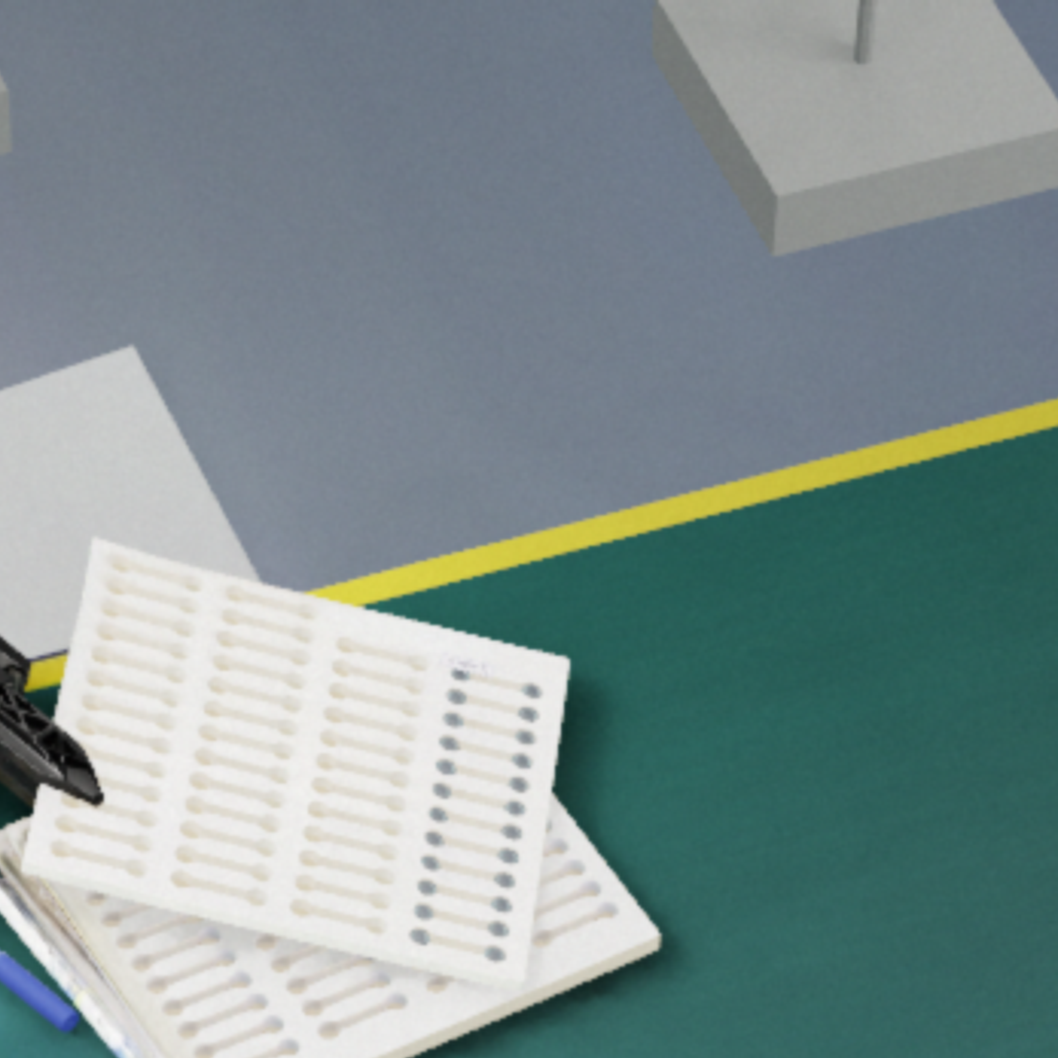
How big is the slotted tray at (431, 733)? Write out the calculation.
Real size ~ 24.2 cm
Opposite edges: (58, 705), (545, 822)
Size in the image = sqrt((545 - 58)**2 + (822 - 705)**2) = 501 px
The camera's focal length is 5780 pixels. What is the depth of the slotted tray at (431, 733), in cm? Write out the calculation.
Depth = focal length * real size / size in the image = 5780 * 24.2 / 501 = 279.2 cm
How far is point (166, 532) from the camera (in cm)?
401.2
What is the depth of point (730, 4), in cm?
182.0
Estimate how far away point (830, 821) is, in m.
2.862
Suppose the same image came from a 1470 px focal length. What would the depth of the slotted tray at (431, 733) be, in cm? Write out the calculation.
Depth = focal length * real size / size in the image = 1470 * 24.2 / 501 = 71.0 cm
